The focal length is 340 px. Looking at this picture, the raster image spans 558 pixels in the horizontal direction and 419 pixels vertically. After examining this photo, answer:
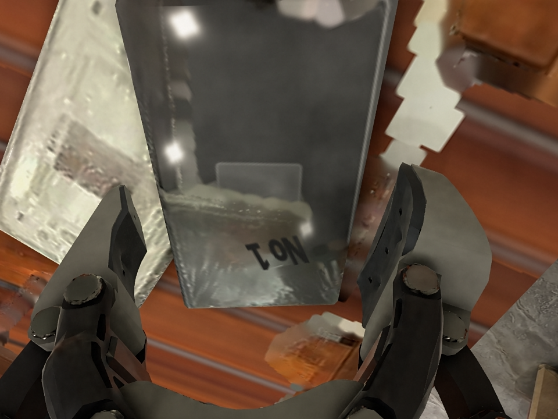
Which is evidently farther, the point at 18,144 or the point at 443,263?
the point at 18,144

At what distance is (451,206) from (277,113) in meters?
0.057

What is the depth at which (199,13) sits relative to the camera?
90mm

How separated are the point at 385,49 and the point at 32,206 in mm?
154

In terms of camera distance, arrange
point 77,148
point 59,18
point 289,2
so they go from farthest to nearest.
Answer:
point 77,148 → point 59,18 → point 289,2

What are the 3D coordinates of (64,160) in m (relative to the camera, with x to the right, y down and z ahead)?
(-0.086, -0.020, 0.136)

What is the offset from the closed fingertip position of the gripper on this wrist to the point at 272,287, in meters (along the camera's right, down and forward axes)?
(0.005, 0.043, 0.018)

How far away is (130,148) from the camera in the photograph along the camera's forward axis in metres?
0.130

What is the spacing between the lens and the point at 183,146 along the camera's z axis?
0.111 m

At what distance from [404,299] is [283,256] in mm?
71

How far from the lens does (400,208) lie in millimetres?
93

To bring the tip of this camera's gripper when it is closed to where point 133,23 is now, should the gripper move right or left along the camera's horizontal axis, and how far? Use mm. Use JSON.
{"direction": "left", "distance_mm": 32}

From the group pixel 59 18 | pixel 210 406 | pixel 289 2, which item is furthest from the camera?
pixel 59 18

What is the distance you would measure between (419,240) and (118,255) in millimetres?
82

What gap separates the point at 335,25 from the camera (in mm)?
92

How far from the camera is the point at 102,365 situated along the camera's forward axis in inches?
2.45

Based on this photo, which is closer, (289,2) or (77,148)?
(289,2)

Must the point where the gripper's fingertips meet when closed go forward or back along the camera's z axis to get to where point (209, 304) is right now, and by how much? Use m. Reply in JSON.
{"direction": "forward", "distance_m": 0.024}

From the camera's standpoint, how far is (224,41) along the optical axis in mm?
94

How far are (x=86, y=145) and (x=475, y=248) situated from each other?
0.136 meters

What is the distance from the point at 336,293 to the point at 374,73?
0.092 metres

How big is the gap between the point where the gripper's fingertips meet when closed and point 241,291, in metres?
0.050

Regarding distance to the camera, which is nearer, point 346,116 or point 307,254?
point 346,116

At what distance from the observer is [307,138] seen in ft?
0.359

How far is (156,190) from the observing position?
13.7cm

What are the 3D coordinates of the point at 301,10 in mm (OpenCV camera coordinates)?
(6, -53, 90)

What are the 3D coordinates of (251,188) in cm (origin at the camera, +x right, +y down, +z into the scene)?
(-0.9, -0.7, 11.9)
